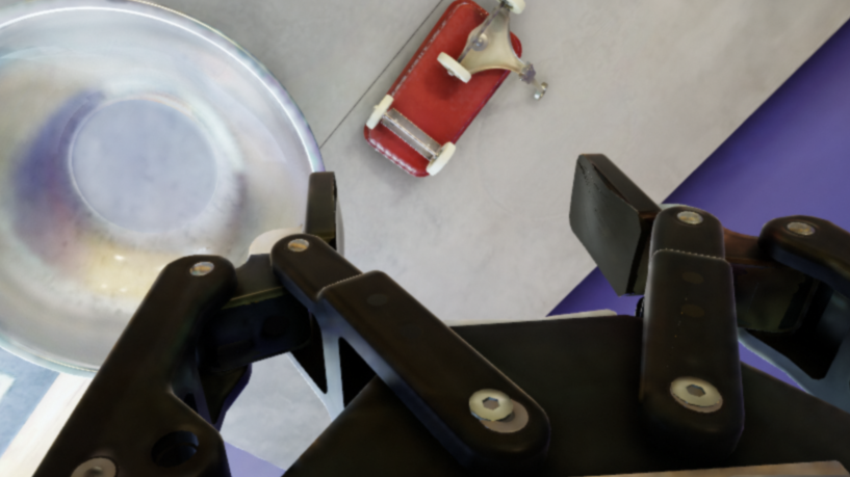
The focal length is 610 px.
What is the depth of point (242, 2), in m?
0.330
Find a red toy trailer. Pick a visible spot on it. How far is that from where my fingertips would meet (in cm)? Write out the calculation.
Where the fingertips would meet: pixel (451, 190), depth: about 17.1 cm
Red toy trailer: pixel (438, 70), depth: about 34.4 cm
Forward = object depth - fingertip depth = 34.4 - 17.1 = 17.3 cm
Right of the fingertips: about 1.6 cm
Down from the fingertips: about -8.9 cm
Distance = sqrt(forward^2 + right^2 + down^2) = sqrt(17.3^2 + 1.6^2 + (-8.9)^2) = 19.5 cm
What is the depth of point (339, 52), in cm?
35.2
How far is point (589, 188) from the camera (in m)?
0.153
